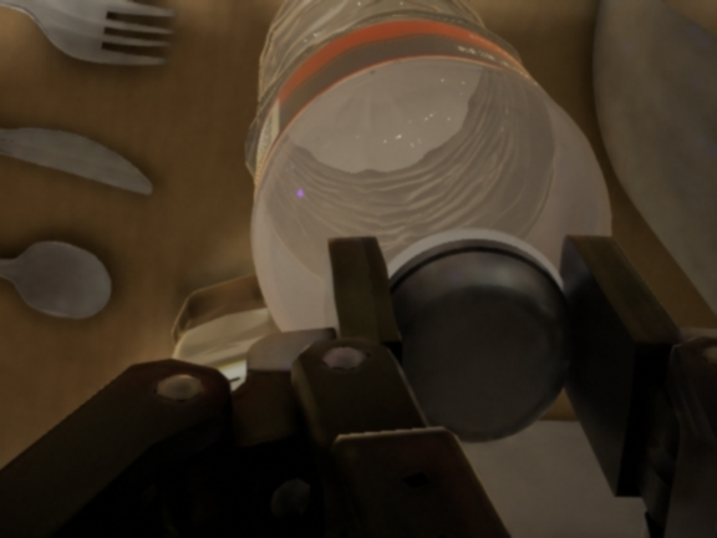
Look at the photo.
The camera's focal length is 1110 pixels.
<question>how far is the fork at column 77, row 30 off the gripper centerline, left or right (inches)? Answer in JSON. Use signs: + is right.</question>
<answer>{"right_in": -4.0}</answer>
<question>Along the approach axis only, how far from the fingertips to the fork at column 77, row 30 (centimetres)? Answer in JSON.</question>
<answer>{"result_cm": 25.3}</answer>
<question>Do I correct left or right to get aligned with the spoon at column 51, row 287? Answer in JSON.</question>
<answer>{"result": "left"}</answer>
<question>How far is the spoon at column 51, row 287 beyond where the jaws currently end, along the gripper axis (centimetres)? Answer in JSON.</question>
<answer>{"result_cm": 26.6}</answer>
